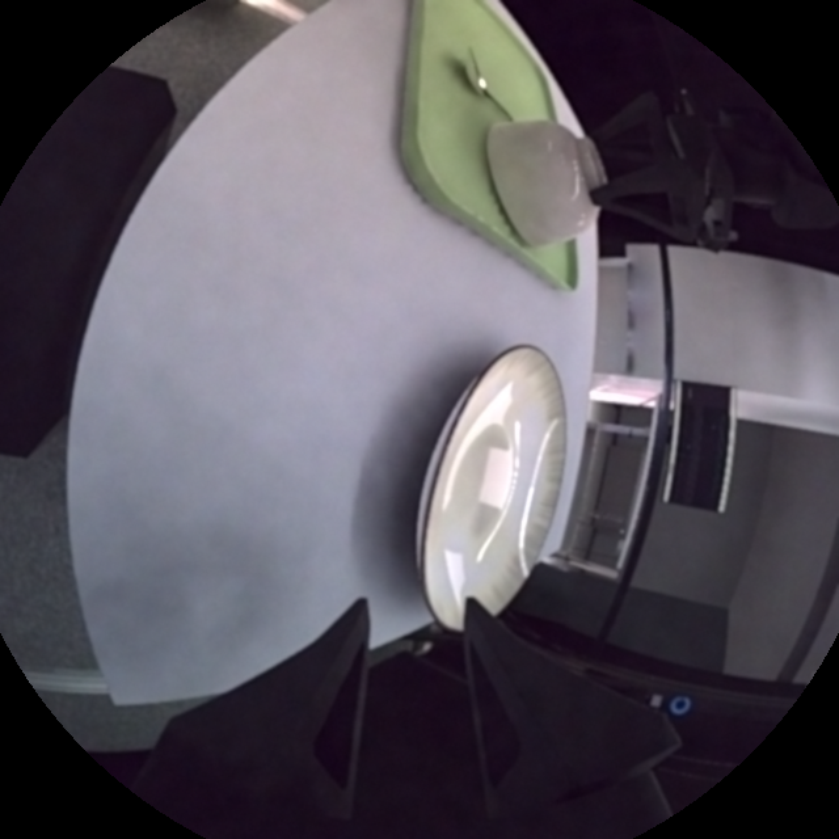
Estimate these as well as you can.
* **the bowl @ [553, 163] side-to-side offset from the fingertips:** Right: 9.0 centimeters.
* **TCP lateral offset to the beige plate @ [517, 407]:** Right: 7.0 centimeters.
* **gripper tip distance to pixel [404, 619]:** 9.8 centimeters.
* **end effector aim correction toward pixel [264, 446]:** Left: 5.2 centimeters / up: 5.2 centimeters.
* **pixel [239, 201] lateral side relative to the gripper:** Left.
* **distance camera to the bowl @ [553, 163]:** 15.3 centimeters.
* **Hand cam up/down from the gripper's centerline for the bowl @ [553, 163]:** Up.
